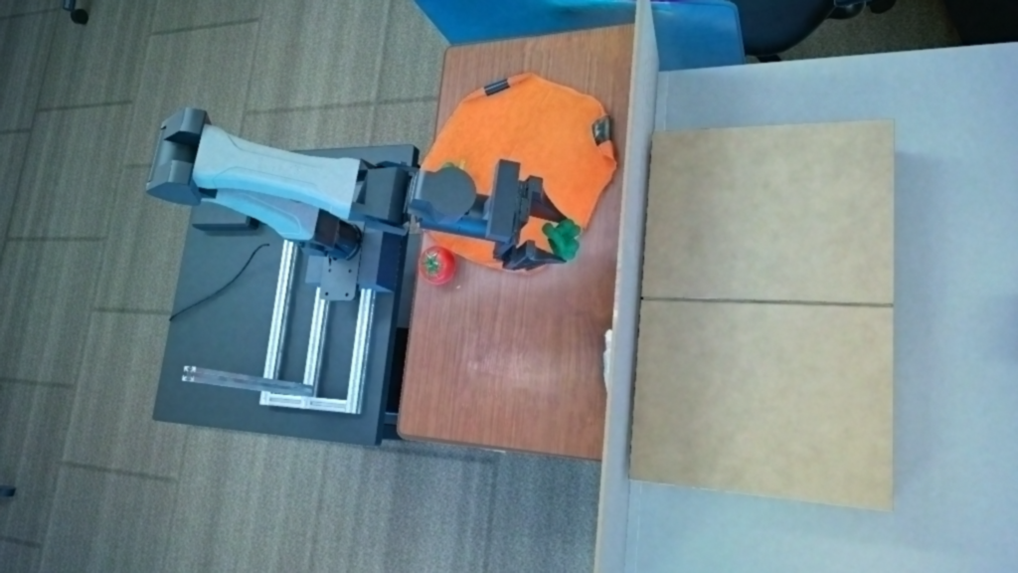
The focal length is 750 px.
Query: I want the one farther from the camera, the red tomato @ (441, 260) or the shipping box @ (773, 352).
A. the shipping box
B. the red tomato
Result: B.
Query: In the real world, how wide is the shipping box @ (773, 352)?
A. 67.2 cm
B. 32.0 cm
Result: B.
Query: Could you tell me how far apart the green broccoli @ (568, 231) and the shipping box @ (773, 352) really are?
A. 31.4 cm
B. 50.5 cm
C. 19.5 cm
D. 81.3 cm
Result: A.
